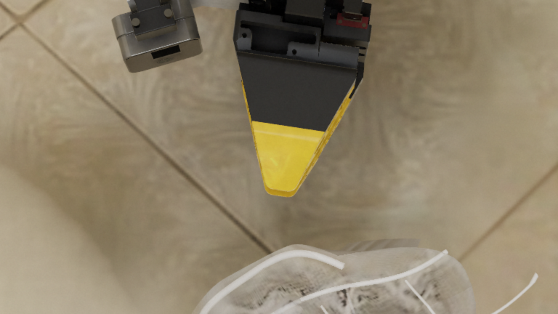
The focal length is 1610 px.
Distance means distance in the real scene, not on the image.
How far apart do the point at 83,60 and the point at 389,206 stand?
201 mm

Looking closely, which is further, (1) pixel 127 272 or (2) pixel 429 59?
(2) pixel 429 59

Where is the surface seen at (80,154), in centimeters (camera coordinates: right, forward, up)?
(-11.3, 91.2, 0.1)

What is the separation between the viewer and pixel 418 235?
34.80 inches

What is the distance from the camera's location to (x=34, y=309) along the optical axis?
868 millimetres

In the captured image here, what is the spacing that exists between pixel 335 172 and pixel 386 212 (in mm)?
38

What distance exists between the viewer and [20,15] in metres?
0.957

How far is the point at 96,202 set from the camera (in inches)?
35.34

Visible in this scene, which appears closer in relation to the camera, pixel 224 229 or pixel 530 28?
pixel 224 229

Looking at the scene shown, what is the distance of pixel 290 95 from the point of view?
78.8cm

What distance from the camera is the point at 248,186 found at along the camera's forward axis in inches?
35.45

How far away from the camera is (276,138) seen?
0.787m

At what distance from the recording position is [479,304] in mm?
864

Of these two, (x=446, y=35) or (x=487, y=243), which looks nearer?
(x=487, y=243)

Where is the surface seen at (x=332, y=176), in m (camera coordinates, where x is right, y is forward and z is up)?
(0.030, 0.902, -0.011)

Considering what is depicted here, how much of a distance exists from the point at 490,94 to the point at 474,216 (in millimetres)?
79

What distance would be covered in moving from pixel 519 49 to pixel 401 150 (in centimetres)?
9.8

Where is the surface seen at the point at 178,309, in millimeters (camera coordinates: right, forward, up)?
(-54, 866, -82)

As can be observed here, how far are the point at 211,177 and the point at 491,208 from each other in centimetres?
15.7

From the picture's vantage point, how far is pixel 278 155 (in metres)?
0.794

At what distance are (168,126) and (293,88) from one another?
0.492ft
